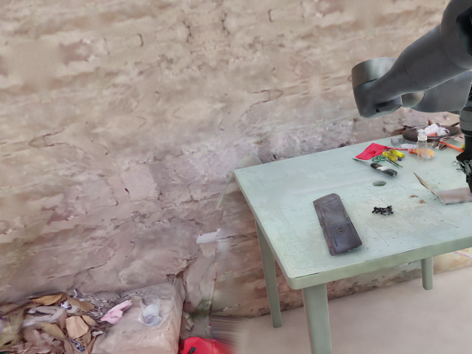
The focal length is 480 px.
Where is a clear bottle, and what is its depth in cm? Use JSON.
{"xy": [423, 155], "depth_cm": 158.4}
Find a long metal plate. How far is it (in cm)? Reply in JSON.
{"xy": [332, 227], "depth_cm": 128.8}
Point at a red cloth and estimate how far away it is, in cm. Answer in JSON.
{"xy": [376, 151], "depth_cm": 174.9}
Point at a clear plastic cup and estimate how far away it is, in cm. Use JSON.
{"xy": [149, 306], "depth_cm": 173.8}
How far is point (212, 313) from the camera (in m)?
2.083
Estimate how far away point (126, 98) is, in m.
1.717
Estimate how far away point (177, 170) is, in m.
1.834
